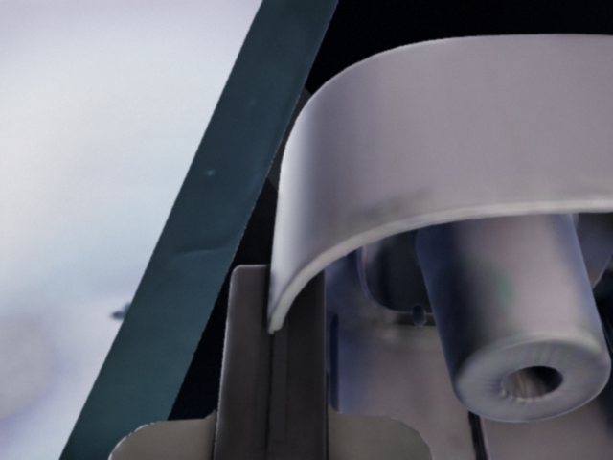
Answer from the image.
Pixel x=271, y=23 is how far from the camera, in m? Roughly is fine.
Pixel x=271, y=23 is at a depth of 0.29 m.

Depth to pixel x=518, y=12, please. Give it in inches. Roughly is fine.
The z-distance from the camera to pixel x=518, y=12 is 54 in.

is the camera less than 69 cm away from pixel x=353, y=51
No

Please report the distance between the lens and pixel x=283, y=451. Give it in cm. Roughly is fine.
The distance between the lens and pixel x=283, y=451 is 8 cm.

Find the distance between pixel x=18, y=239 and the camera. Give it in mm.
Seen from the camera, pixel x=18, y=239 lies at a depth of 299 mm.

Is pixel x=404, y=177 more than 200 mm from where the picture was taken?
No

